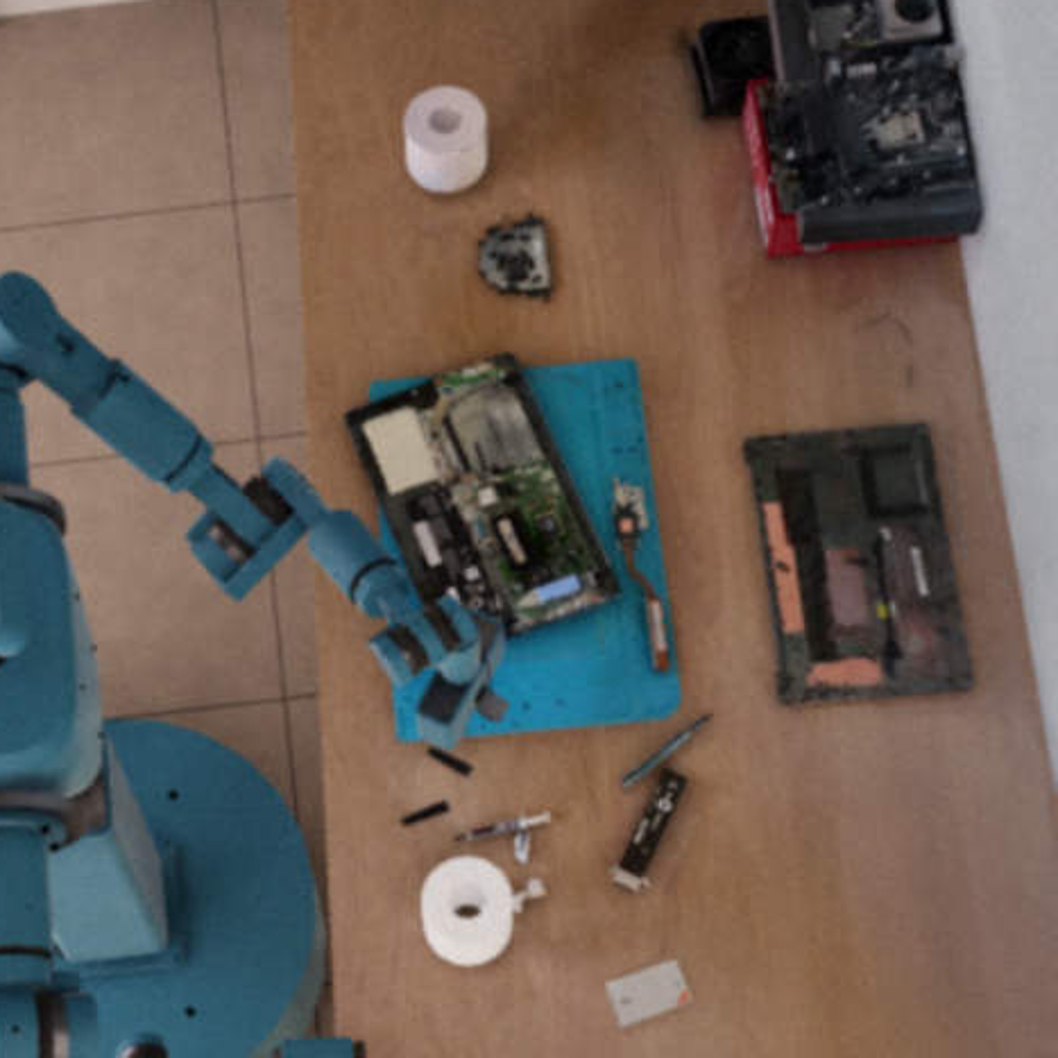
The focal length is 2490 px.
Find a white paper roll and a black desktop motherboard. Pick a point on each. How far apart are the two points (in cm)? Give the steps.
White paper roll: pixel (461, 164), depth ~ 327.3 cm
Black desktop motherboard: pixel (855, 146), depth ~ 314.6 cm
Gap across the image ~ 49.2 cm
Depth gap = 327.3 - 314.6 = 12.7 cm
Total distance = sqrt(gap across the image**2 + depth gap**2) = sqrt(49.2**2 + 12.7**2) = 50.8 cm
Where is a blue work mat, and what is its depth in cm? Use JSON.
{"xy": [578, 420], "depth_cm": 318.1}
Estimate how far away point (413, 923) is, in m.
2.927
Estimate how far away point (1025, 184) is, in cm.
289.5
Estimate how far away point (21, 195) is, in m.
4.244
